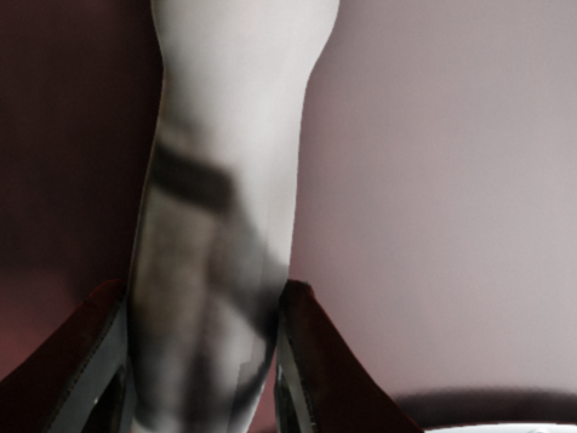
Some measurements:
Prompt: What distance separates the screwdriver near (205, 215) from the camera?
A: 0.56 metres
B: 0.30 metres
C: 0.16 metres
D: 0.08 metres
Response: D

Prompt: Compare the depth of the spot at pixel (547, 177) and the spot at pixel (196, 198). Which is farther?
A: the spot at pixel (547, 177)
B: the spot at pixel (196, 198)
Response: A

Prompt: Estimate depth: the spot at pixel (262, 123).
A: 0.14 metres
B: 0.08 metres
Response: B

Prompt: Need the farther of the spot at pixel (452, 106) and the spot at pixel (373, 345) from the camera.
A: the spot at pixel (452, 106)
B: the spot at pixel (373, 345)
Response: B

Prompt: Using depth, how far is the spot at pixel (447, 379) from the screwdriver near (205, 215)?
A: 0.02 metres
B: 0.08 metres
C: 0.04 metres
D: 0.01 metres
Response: B

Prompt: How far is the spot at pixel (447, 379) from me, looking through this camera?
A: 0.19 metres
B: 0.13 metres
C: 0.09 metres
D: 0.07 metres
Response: B

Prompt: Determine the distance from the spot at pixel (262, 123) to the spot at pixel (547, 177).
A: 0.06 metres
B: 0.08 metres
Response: A

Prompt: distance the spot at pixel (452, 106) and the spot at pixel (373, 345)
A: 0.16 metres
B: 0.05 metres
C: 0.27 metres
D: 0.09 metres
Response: B

